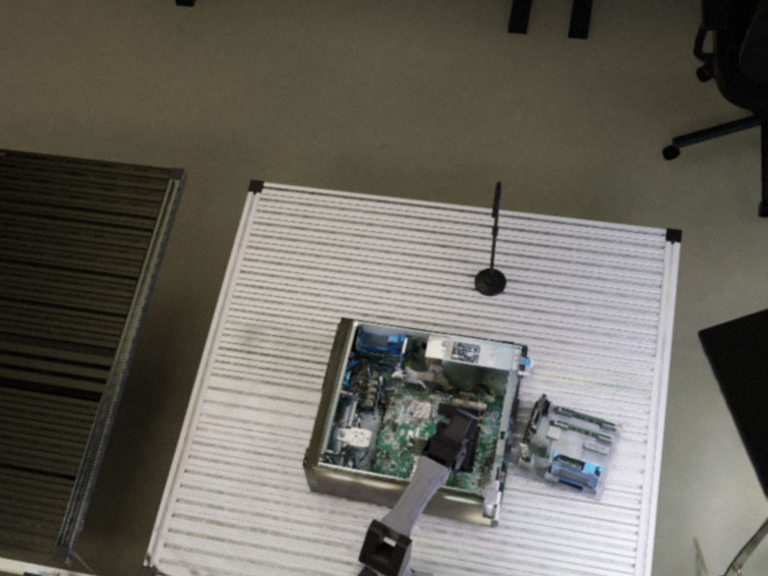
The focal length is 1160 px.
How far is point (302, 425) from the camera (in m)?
2.993
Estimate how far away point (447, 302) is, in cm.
309.8
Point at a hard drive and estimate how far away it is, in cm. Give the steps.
Pixel: (570, 473)
Edge pixels: (551, 463), (597, 478)
Size in pixels = sqrt((597 - 551)^2 + (478 - 463)^2) = 48 px
Physical size: about 10.9 cm
Depth = focal length * physical size / size in pixels = 1160 * 10.9 / 48 = 263.4 cm
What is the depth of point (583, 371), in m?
2.961
